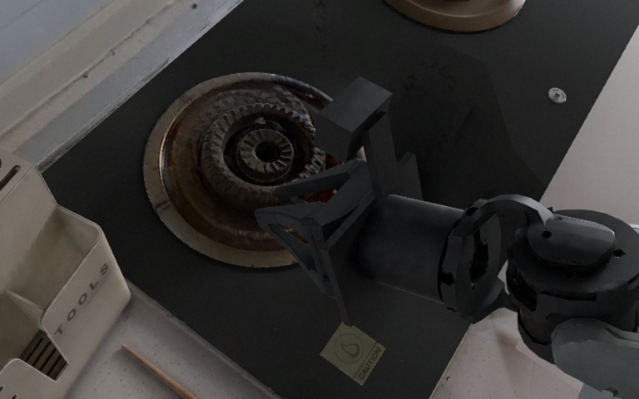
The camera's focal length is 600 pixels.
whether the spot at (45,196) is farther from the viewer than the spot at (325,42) no
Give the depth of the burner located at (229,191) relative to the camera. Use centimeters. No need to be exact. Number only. 55
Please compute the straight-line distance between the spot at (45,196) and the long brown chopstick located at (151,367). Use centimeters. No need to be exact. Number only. 17
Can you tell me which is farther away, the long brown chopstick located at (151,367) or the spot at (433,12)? spot at (433,12)
